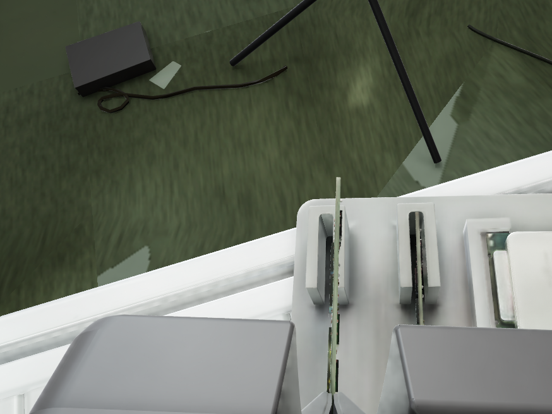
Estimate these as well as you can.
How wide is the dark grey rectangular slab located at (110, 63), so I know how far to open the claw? approx. 21 cm
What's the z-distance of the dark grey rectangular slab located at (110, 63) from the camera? approx. 139 cm
